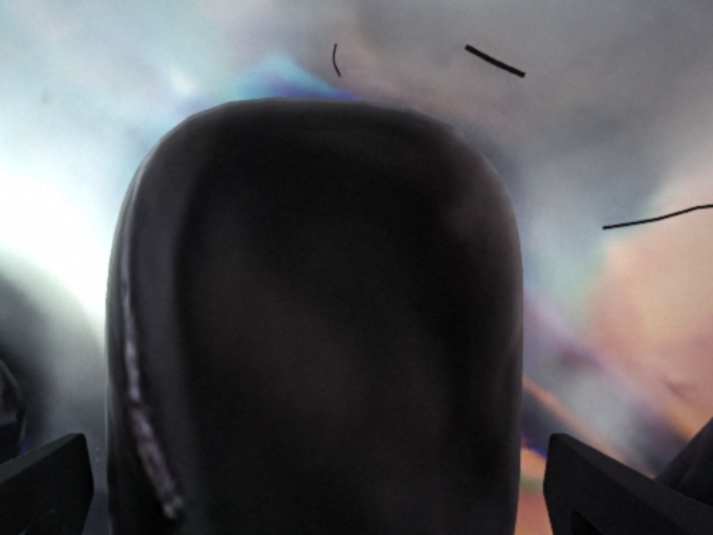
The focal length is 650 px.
Report the point-to-point distance between the surface at (431, 312) and the surface at (463, 335).
Answer: 0.8 centimeters
From the camera's point of view, is the surface at (443, 149) or the surface at (494, 502) farther away?
Answer: The surface at (494, 502)
What's the camera's distance to the surface at (419, 121)?
Answer: 11.6 centimeters
which one closer to camera, the surface at (476, 512) or the surface at (163, 187)?
Answer: The surface at (163, 187)
So how far away from us is the surface at (431, 312) in this picture?
Answer: 10.8 centimeters
4.5 centimeters — is the surface at (463, 335) closer than that to the camera?
Answer: Nope
